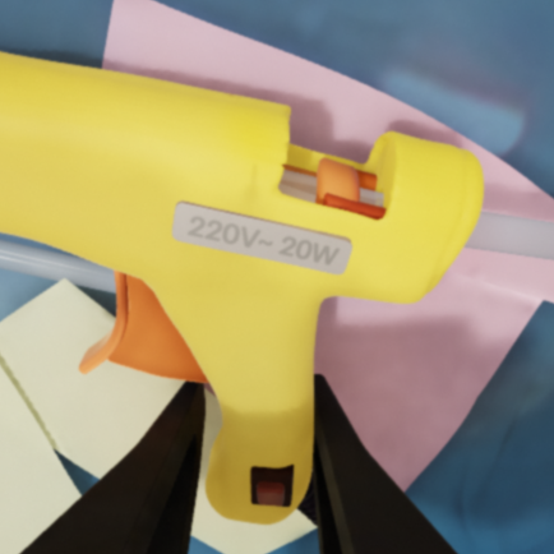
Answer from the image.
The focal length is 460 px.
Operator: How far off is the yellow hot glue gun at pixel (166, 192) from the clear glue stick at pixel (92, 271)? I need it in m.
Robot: I get 0.064 m.
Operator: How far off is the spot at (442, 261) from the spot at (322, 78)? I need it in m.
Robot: I get 0.051 m.
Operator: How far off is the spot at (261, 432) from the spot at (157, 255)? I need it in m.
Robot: I get 0.050 m.
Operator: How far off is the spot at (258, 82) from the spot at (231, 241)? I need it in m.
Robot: I get 0.047 m.
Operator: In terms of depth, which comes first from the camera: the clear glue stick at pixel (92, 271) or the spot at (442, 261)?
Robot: The spot at (442, 261) is closer.
